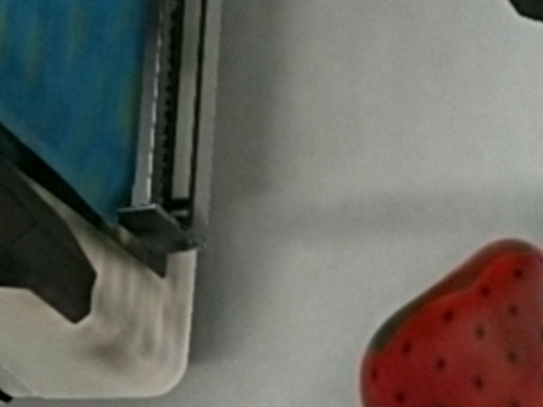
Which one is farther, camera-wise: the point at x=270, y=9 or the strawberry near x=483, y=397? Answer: point at x=270, y=9
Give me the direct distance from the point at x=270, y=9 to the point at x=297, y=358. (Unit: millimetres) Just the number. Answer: 78
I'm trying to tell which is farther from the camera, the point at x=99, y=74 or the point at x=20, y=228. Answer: point at x=99, y=74
